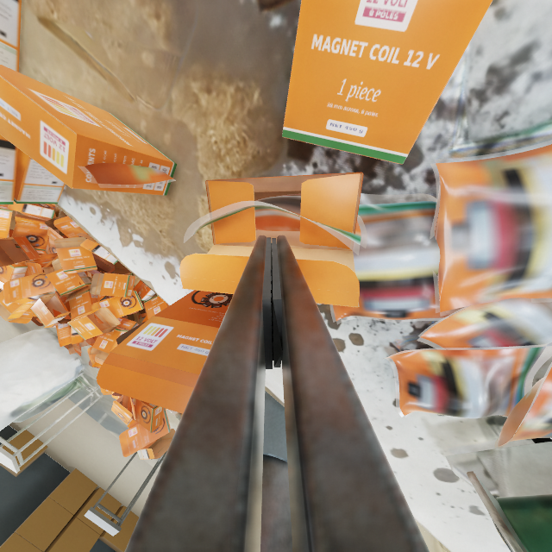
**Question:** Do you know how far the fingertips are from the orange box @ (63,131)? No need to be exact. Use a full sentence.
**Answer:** Right now, the orange box @ (63,131) is 0.20 m from the gripper tips.

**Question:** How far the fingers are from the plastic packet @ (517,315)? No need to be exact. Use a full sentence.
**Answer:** From the end effector fingertips to the plastic packet @ (517,315) it is 0.24 m.

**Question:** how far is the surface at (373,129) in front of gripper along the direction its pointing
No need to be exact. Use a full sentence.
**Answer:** The approach-axis offset between the TCP and the surface at (373,129) is 0.09 m.

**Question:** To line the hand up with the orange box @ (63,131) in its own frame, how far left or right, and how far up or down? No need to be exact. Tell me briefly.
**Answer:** It's 0.16 m to the left and 0.07 m up.

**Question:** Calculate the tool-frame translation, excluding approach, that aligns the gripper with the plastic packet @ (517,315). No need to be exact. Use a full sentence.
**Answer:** The gripper should go 0.22 m to the right and 0.07 m down.

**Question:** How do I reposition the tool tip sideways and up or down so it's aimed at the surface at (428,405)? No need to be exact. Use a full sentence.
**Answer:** To center the surface at (428,405) on the tool axis, the gripper moves 0.20 m to the right and 0.22 m down.

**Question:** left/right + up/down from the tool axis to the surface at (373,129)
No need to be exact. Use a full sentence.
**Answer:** To aim the arm at the surface at (373,129), jog it 0.08 m to the right and 0.07 m up.

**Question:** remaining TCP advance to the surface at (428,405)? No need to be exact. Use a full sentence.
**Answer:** Measured along the approach axis, the fingertips are short of the surface at (428,405) by 0.04 m.

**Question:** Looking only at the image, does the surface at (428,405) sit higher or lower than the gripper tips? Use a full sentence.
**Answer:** In the image, the surface at (428,405) appears lower than the gripper tips.

